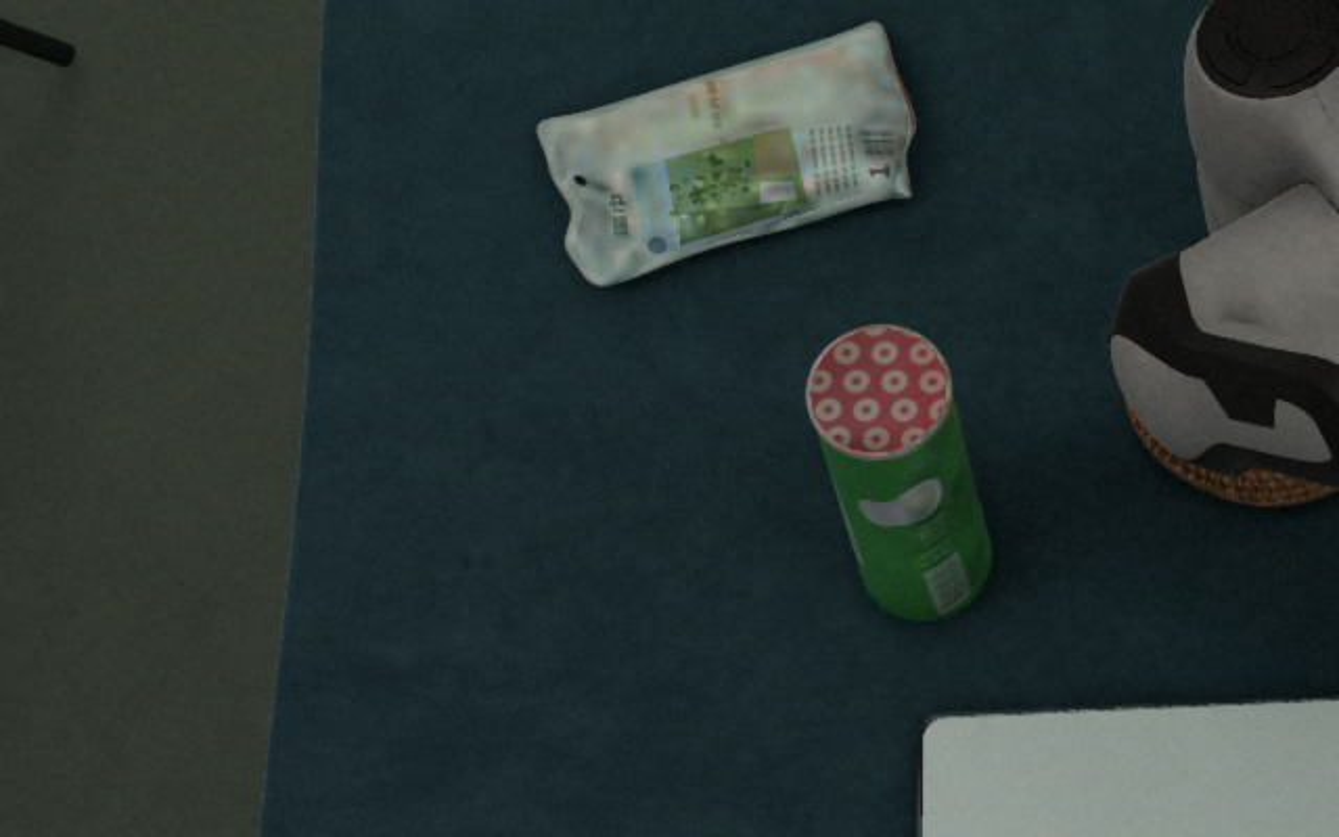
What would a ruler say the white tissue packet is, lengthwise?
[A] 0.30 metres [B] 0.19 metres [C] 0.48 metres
B
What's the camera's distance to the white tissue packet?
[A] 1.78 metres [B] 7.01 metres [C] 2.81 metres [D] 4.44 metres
C
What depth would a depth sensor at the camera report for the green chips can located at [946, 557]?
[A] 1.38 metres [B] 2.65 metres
B
